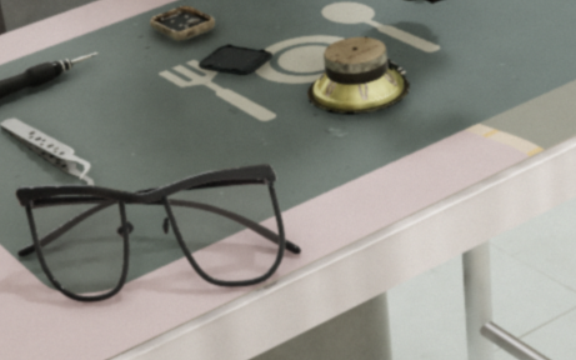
which one is more distant the spot at (552, 65) or the black eyeglasses near (230, 234)
The spot at (552, 65).
Do you think the black precision screwdriver near (41, 73) or the spot at (360, 246) is closer to the camera?
The spot at (360, 246).
How far back from the lens is the round gold component near (364, 90), in millimetres?
Roughly 822 mm.
From the black watch cover near (229, 61), how far is the black precision screwdriver near (41, 73), in millimetres?
Roughly 119 mm.
Please report the distance between the lens and the curved metal tweezers near (20, 133). Answer in millimetres.
Roughly 834 mm.
I'd like the distance from the camera to the black watch cover near (229, 61). Answer in millimetres.
Roughly 897 mm.
Give me the range from the camera to the spot at (462, 214). Answer in millimetres.
Roughly 730 mm.
